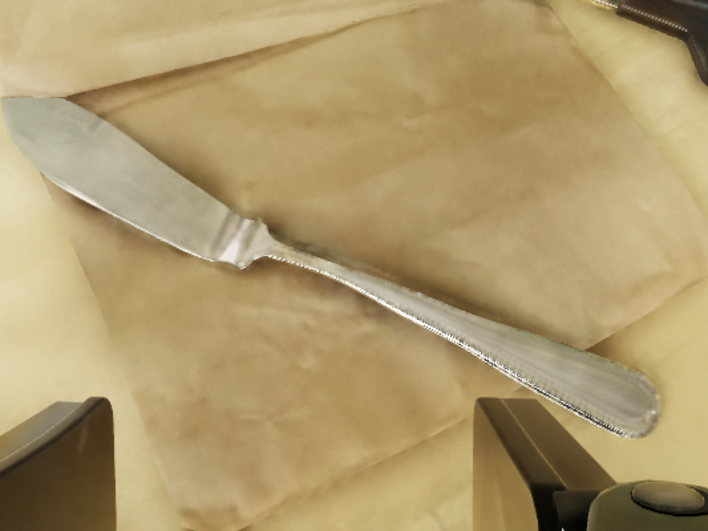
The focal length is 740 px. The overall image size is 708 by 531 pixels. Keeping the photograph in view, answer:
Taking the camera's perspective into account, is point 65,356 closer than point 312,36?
Yes

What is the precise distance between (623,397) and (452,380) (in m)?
0.044

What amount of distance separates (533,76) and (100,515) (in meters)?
0.188

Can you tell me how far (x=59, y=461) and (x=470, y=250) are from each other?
0.471 feet

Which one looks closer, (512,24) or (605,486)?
(605,486)

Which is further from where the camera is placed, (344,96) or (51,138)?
(344,96)

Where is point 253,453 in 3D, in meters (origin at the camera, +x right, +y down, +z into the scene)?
(-0.025, 0.046, 0.181)

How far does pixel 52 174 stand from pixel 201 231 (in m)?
0.041

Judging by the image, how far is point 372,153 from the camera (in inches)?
8.63

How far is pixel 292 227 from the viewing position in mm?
208

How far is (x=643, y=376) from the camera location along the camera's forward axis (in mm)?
192

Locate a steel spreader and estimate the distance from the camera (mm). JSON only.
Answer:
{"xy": [607, 398], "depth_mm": 189}

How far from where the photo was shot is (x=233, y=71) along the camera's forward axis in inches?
9.09

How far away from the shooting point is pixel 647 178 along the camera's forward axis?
0.711 feet

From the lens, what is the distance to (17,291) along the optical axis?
0.663ft

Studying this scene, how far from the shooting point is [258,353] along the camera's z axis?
7.58 inches

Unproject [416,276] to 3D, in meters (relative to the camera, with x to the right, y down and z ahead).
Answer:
(0.017, 0.003, 0.202)

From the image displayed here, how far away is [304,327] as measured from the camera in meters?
0.196
